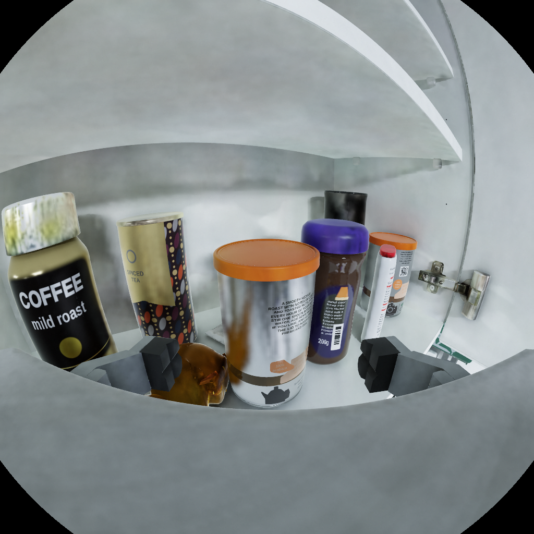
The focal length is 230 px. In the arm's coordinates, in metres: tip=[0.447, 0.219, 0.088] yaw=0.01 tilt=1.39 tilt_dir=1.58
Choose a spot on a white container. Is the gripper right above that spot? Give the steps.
White container: pixel (388, 269)
Spot straight below the gripper: (268, 456)
Offset right in the image ≈ 0.121 m
Offset up in the image ≈ 0.128 m
Image right, in the arm's axes = (cos(yaw), sin(yaw)) = (cos(0.01), sin(0.01)) = (1.000, 0.010)
Image up, in the arm's axes = (-sin(yaw), cos(yaw)) = (-0.010, 1.000)
Move = offset right * image right + offset up * image up = 0.121 * (1.000, 0.010) + 0.128 * (-0.010, 1.000) = (0.120, 0.129) m
Goal = tip + move = (0.447, 0.219) + (0.120, 0.129) = (0.567, 0.348) m
Distance to move = sqrt(0.120^2 + 0.129^2) = 0.176 m
Lined up (within 0.02 m)? 0.176 >= 0.02, so no
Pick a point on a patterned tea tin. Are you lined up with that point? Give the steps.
Patterned tea tin: pixel (152, 274)
Spot straight below the gripper: (268, 456)
Offset right in the image ≈ -0.115 m
Offset up in the image ≈ 0.112 m
Image right, in the arm's axes = (cos(yaw), sin(yaw)) = (cos(0.01), sin(0.01)) = (1.000, 0.010)
Image up, in the arm's axes = (-sin(yaw), cos(yaw)) = (-0.010, 1.000)
Move = offset right * image right + offset up * image up = -0.115 * (1.000, 0.010) + 0.112 * (-0.010, 1.000) = (-0.116, 0.111) m
Goal = tip + move = (0.447, 0.219) + (-0.116, 0.111) = (0.331, 0.330) m
Distance to move = sqrt((-0.116)^2 + 0.111^2) = 0.161 m
Lined up (within 0.02 m)? 0.161 >= 0.02, so no
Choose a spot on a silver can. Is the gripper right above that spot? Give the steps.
Silver can: pixel (250, 315)
Spot straight below the gripper: (268, 456)
Offset right in the image ≈ -0.013 m
Offset up in the image ≈ 0.049 m
Image right, in the arm's axes = (cos(yaw), sin(yaw)) = (cos(0.01), sin(0.01)) = (1.000, 0.010)
Image up, in the arm's axes = (-sin(yaw), cos(yaw)) = (-0.010, 1.000)
Move = offset right * image right + offset up * image up = -0.013 * (1.000, 0.010) + 0.049 * (-0.010, 1.000) = (-0.013, 0.049) m
Goal = tip + move = (0.447, 0.219) + (-0.013, 0.049) = (0.434, 0.268) m
Distance to move = sqrt((-0.013)^2 + 0.049^2) = 0.051 m
Lined up (within 0.02 m)? 0.051 >= 0.02, so no
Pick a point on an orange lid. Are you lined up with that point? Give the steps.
Orange lid: pixel (270, 253)
Spot straight below the gripper: (268, 456)
Offset right in the image ≈ 0.001 m
Offset up in the image ≈ 0.078 m
Image right, in the arm's axes = (cos(yaw), sin(yaw)) = (cos(0.01), sin(0.01)) = (1.000, 0.010)
Image up, in the arm's axes = (-sin(yaw), cos(yaw)) = (-0.010, 1.000)
Move = offset right * image right + offset up * image up = 0.001 * (1.000, 0.010) + 0.078 * (-0.010, 1.000) = (0.000, 0.078) m
Goal = tip + move = (0.447, 0.219) + (0.000, 0.078) = (0.447, 0.297) m
Distance to move = sqrt(0.000^2 + 0.078^2) = 0.078 m
Lined up (within 0.02 m)? 0.078 >= 0.02, so no
